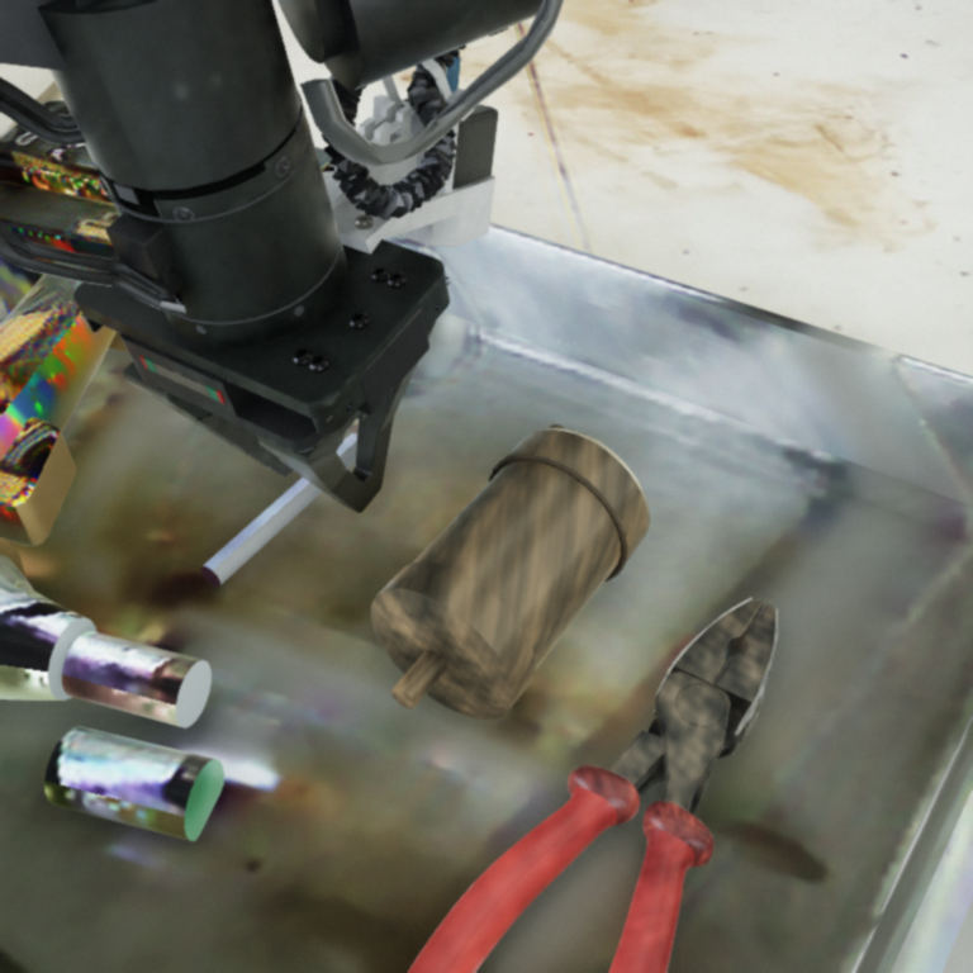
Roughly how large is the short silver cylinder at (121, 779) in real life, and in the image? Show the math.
Physical size ≈ 4.8 cm
Edges: (48, 761), (215, 803)
Size in pixels = √((215 - 48)² + (803 - 761)²) = 172 px
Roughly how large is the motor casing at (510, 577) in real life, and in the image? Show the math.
Physical size ≈ 10.4 cm
Edges: (397, 702), (620, 458)
Size in pixels = √((620 - 397)² + (702 - 458)²) = 331 px
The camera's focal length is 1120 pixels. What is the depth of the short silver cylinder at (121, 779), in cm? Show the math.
Depth = focal length × physical size / size in pixels = 1120 × 4.8 / 172 = 31.3 cm
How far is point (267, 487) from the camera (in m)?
0.42
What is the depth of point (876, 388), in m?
0.39
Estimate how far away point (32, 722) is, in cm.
34.9
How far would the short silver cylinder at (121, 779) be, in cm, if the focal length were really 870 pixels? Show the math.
Depth = focal length × physical size / size in pixels = 870 × 4.8 / 172 = 24.3 cm
